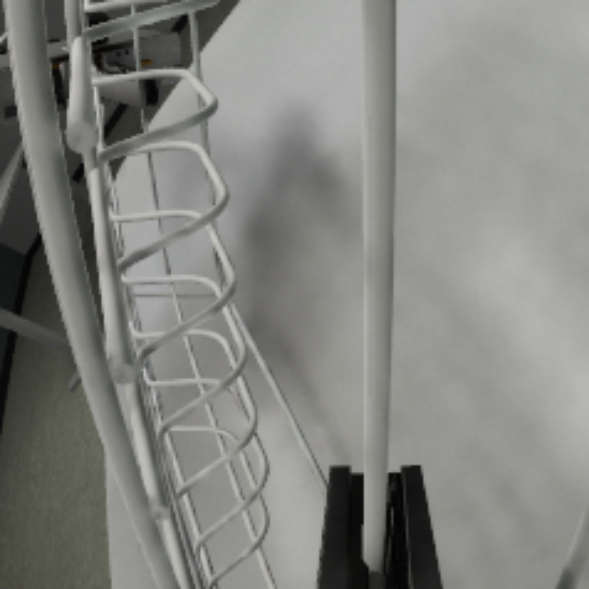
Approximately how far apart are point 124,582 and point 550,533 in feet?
1.31

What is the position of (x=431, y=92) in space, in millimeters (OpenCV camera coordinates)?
(96, -142, 420)

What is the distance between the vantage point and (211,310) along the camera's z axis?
0.17 meters

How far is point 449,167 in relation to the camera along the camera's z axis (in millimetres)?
376

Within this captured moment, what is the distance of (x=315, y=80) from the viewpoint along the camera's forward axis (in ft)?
1.90

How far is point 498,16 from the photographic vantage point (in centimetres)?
39.0

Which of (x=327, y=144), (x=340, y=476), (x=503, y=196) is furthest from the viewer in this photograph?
(x=327, y=144)

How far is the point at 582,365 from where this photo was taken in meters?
0.25

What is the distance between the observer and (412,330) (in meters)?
0.35

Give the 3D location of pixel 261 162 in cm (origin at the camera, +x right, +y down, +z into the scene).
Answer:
(-3.3, -12.8, 60.0)

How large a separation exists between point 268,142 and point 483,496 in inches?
16.89

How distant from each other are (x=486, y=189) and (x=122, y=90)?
10.01 inches

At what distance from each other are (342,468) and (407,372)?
0.23 m

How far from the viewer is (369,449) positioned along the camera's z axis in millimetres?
83

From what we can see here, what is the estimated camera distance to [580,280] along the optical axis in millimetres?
270

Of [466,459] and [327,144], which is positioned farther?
[327,144]

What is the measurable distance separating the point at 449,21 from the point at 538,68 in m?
0.12

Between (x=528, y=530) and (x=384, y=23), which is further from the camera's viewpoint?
(x=528, y=530)

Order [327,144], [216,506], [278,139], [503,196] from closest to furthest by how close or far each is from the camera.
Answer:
1. [503,196]
2. [216,506]
3. [327,144]
4. [278,139]

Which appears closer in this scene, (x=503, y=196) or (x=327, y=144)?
(x=503, y=196)

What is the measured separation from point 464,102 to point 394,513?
339mm

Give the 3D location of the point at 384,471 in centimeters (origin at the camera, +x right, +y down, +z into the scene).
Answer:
(1.2, 2.5, 8.5)

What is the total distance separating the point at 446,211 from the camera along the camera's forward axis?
0.36m
